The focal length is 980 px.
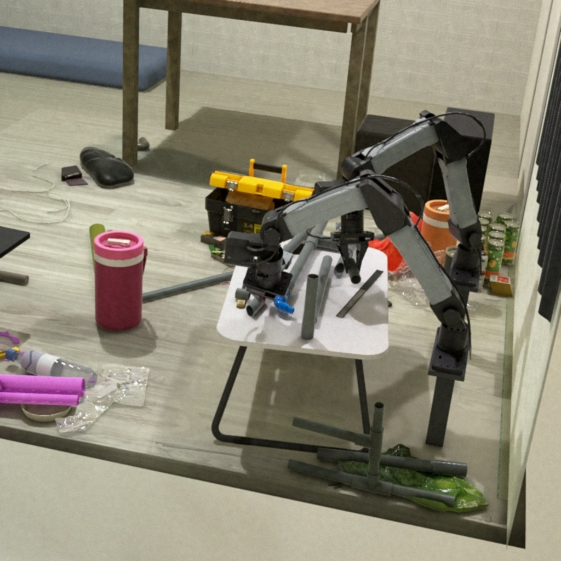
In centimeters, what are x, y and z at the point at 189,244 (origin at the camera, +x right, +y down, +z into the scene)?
(-30.1, -12.1, 324.5)

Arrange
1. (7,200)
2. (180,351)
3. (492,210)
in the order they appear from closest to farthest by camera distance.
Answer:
(180,351) < (7,200) < (492,210)

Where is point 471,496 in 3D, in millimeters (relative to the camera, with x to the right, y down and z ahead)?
(415, 470, 2122)

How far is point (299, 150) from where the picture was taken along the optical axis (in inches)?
165.40

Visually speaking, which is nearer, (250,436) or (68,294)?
(250,436)

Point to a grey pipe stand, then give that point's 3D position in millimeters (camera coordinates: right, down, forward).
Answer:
[361,439], at (172, 336, 2062)

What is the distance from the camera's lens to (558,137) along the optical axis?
214.8 centimetres

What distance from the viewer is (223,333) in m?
2.22

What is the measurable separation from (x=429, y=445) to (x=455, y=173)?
2.219 ft

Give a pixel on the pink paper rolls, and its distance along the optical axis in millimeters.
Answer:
(24, 386), 2311 millimeters

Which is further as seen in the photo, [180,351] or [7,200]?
[7,200]

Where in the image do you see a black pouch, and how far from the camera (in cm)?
(104, 173), 363.6 cm

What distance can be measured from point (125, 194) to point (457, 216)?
4.917 feet

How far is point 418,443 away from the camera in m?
2.32

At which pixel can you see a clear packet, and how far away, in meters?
(91, 405), 2.337 meters

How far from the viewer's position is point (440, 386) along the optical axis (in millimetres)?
2244

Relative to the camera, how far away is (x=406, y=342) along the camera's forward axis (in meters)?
2.76

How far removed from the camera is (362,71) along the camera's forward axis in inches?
158.14

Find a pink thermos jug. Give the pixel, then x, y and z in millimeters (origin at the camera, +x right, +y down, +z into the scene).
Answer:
[126, 295], at (-415, 39, 2637)

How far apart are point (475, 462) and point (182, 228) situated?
147.4 centimetres

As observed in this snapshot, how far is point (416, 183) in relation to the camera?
3545mm

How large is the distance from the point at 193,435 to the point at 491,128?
5.988 ft
